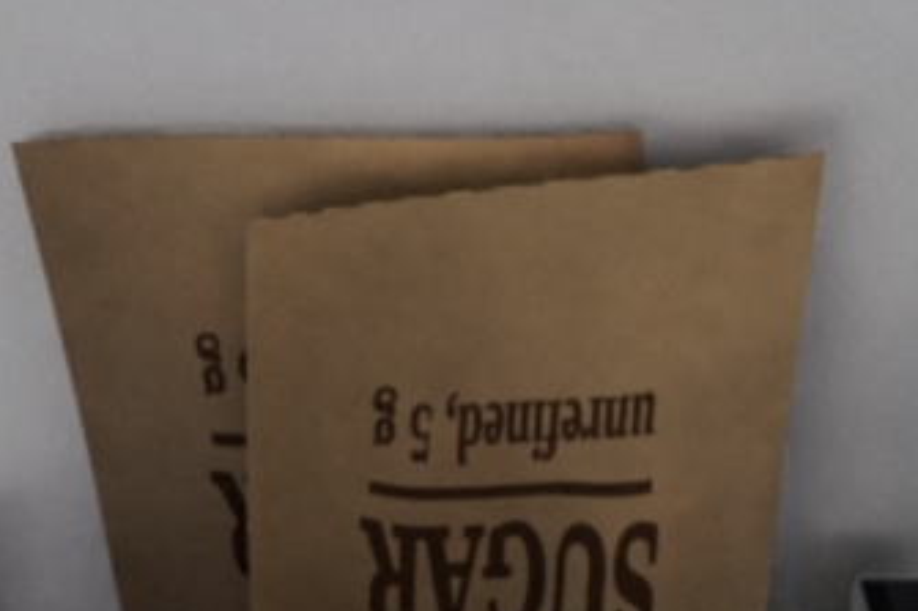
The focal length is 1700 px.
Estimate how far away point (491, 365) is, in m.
0.101
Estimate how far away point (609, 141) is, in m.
0.103
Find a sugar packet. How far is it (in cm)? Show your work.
Location: (560, 590)
Edges: (246, 519), (775, 519)
Size in the image = 775 - 246 = 529 px
Physical size: about 3.3 cm
Depth = focal length * physical size / size in the image = 1700 * 3.3 / 529 = 10.6 cm
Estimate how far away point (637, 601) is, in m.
0.106
